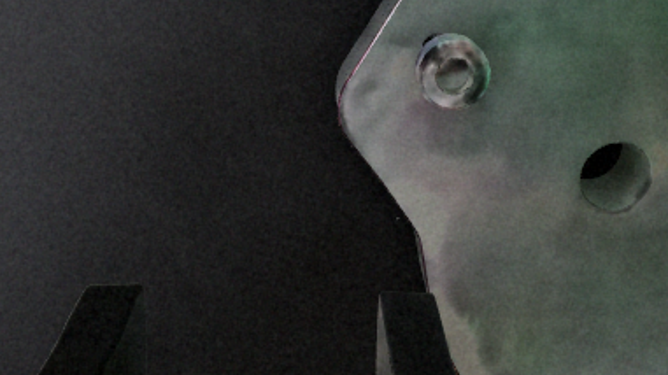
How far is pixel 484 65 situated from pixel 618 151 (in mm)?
67

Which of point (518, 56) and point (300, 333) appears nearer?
point (518, 56)

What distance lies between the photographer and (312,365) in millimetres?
242

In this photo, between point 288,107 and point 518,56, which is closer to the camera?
point 518,56

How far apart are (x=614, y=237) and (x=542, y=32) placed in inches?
1.86

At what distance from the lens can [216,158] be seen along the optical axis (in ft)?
0.737

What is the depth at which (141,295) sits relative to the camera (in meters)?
0.126

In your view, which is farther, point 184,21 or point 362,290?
point 362,290

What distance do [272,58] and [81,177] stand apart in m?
0.053

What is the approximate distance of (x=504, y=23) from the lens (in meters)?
0.194

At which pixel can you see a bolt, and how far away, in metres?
(456, 69), 0.178 metres

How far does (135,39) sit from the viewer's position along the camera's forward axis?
216mm

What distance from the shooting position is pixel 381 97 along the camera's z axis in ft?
0.651

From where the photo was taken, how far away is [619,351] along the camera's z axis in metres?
0.217

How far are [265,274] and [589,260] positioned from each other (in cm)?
7.6

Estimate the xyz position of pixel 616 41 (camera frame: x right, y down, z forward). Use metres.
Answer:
(0.056, -0.029, 0.196)

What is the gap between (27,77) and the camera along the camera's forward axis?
21.8 centimetres

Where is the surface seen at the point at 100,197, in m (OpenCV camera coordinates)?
(-0.055, 0.002, 0.227)
